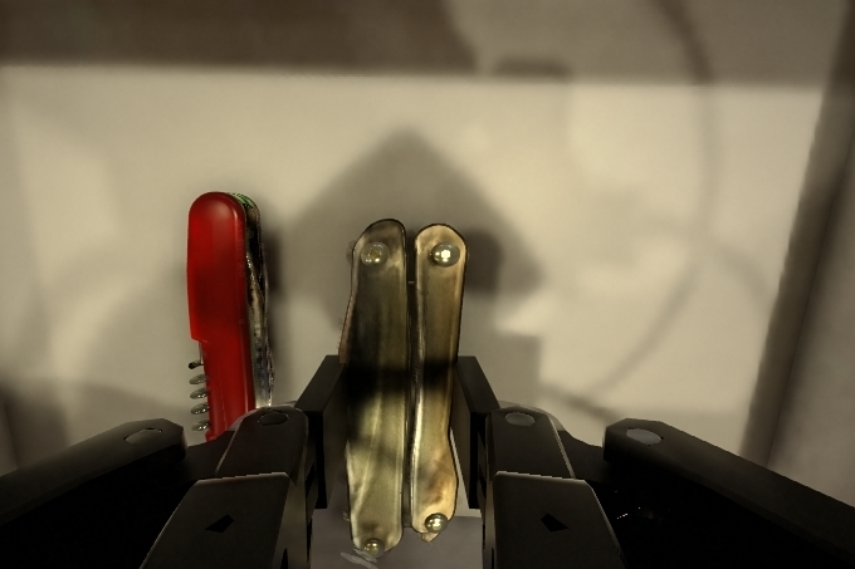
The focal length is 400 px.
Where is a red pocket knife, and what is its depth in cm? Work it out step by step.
Position in the image: (240, 310)
Opposite edges: (188, 317), (266, 313)
Size in pixels = √((266 − 188)² + (317 − 313)²) = 78 px
Real size ≈ 2.4 cm
Distance from the camera = focal length × real size / size in pixels = 400 × 2.4 / 78 = 12.3 cm
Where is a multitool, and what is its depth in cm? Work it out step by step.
Position in the image: (423, 347)
Opposite edges: (347, 393), (452, 397)
Size in pixels = √((452 − 347)² + (397 − 393)²) = 105 px
Real size ≈ 2.8 cm
Distance from the camera = focal length × real size / size in pixels = 400 × 2.8 / 105 = 10.7 cm
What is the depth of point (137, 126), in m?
0.13
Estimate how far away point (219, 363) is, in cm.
13.2
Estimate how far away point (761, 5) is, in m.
0.12
